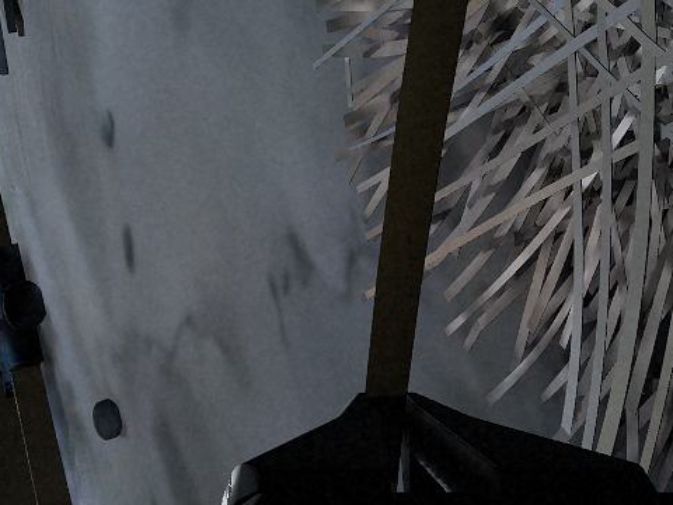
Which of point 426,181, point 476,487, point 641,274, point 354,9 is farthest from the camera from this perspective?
point 354,9

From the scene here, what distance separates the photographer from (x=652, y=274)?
2.057 ft

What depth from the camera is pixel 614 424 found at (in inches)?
24.19

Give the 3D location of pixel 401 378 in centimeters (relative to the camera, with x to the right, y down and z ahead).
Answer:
(1.2, 2.3, 17.0)

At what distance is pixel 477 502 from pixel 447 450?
0.033m

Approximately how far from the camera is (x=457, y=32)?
0.129m

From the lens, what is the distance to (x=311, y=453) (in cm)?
12.2

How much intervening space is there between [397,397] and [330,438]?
0.041 metres

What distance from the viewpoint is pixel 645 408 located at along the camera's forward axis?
2.137 ft

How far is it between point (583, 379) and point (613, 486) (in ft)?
2.103

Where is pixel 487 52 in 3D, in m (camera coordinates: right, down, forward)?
(0.117, -0.156, 0.732)

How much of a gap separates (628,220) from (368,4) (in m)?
0.309

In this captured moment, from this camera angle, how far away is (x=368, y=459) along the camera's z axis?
0.118 m

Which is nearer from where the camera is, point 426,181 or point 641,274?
point 426,181

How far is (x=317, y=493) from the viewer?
0.108 metres

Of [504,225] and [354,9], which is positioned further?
[354,9]

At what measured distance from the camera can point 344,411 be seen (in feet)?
0.523
